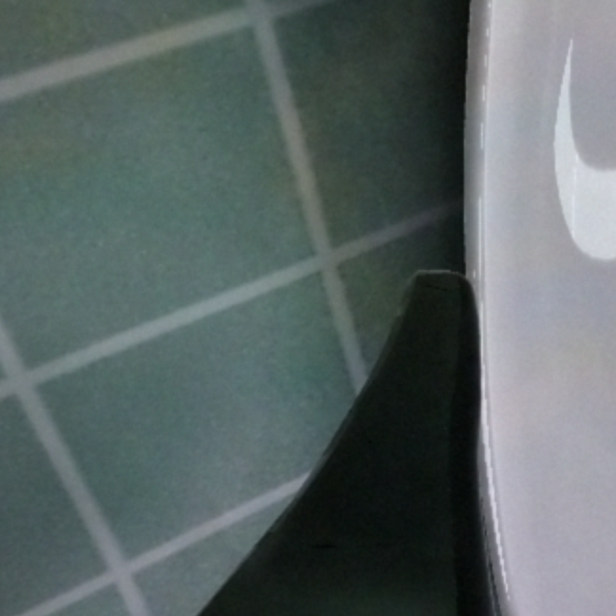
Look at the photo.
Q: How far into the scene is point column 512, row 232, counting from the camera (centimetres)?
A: Around 13.0cm
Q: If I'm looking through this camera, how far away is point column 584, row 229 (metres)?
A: Around 0.139m
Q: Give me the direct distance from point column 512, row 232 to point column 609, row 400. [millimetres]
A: Around 47mm
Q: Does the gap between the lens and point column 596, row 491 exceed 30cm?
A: No
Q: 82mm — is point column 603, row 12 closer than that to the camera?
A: No
